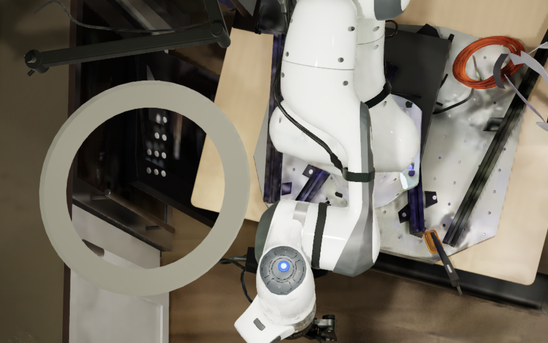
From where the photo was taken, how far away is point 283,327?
2316mm

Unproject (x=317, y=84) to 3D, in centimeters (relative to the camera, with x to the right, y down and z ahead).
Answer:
(6.4, -12.8, 221.8)

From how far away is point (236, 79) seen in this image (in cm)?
301.4

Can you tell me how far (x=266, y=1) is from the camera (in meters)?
2.987

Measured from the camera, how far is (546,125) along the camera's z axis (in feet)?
8.801

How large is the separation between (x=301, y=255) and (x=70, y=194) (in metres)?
0.863

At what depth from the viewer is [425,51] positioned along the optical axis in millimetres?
2899

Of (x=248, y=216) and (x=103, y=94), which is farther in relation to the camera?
(x=248, y=216)

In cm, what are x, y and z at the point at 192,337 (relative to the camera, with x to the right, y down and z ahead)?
(-20.1, 41.1, 376.1)

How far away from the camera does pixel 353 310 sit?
3.693 metres

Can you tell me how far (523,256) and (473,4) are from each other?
50.4cm

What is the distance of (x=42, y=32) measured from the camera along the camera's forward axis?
300.1 centimetres

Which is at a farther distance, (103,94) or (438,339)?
(438,339)

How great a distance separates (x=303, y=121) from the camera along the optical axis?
2514mm

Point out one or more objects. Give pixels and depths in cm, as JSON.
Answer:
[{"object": "thin curved strips", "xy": [517, 60], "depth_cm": 274.8}]

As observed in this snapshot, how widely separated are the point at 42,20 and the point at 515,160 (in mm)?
970

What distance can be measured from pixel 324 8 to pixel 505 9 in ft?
2.702

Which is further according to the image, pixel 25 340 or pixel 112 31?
pixel 112 31
